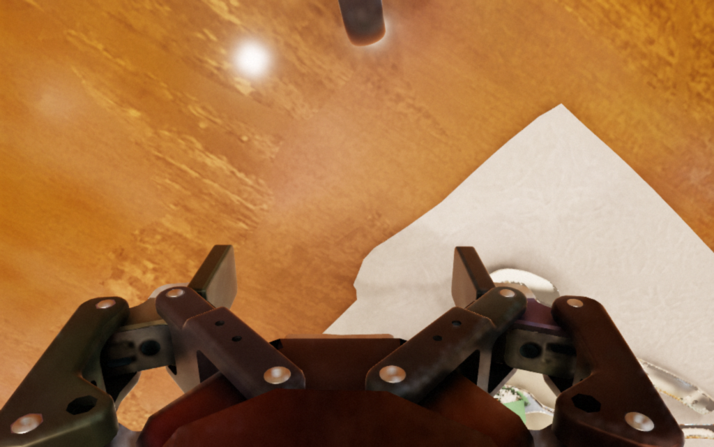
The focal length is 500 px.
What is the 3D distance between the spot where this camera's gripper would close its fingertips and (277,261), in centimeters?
11.5

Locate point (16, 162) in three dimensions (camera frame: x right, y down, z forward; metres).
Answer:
(-0.196, -0.035, 0.291)

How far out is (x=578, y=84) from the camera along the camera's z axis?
0.905 feet

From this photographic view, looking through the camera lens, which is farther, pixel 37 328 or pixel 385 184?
pixel 37 328

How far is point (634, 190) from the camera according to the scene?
0.297m

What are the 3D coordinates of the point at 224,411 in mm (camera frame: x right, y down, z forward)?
(-20, 29, 77)

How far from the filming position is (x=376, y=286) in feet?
1.052

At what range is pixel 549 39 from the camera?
0.875 feet

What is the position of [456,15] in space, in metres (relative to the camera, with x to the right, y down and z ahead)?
(0.052, -0.108, 0.262)

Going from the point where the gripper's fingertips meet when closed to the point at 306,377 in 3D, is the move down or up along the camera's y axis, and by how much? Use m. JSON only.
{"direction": "down", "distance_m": 0.023}

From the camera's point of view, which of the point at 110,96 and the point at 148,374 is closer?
the point at 110,96

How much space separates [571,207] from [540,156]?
0.126ft

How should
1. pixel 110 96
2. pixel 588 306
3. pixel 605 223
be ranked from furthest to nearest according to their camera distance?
pixel 605 223 > pixel 110 96 > pixel 588 306

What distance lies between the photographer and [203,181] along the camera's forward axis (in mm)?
296

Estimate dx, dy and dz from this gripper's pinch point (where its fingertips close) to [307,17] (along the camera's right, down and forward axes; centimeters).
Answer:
(-2.1, -12.0, 5.1)

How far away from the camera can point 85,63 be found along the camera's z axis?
270 millimetres

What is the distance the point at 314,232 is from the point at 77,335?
0.185 m

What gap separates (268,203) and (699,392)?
0.323m

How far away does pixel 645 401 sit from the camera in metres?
0.108

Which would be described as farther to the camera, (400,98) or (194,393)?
(400,98)

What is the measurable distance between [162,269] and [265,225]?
0.241ft

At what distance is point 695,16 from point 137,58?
0.966ft

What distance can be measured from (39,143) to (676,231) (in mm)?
379

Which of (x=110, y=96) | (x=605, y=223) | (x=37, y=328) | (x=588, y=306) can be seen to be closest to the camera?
(x=588, y=306)

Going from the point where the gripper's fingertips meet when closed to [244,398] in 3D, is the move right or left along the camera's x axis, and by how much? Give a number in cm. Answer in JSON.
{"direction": "left", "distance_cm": 2.0}

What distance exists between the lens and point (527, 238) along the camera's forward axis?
30.9 cm

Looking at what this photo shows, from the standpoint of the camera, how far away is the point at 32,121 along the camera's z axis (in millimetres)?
282
